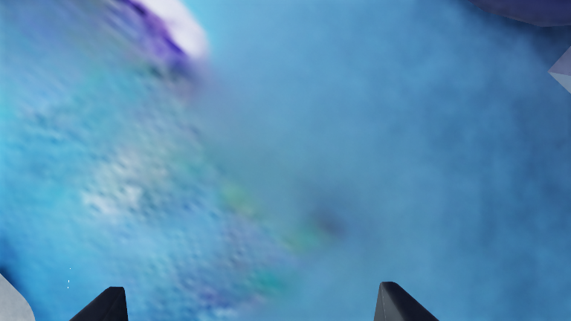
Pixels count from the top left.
In this picture, how far from the camera is the surface at x=415, y=302? A rough figure will do.
About 10cm from the camera.
Which is further into the scene, the surface at x=515, y=10 or the surface at x=114, y=290?
the surface at x=515, y=10
What's the depth to the surface at x=553, y=23? A rough figure will do.
39cm, roughly.
How far away does the surface at x=521, y=13 sit from the point where this was shot? A rough figure will do.
Depth: 38cm.
Give the depth of the surface at x=378, y=310 relative to the camera. A rough figure will do.
It's about 11cm away.
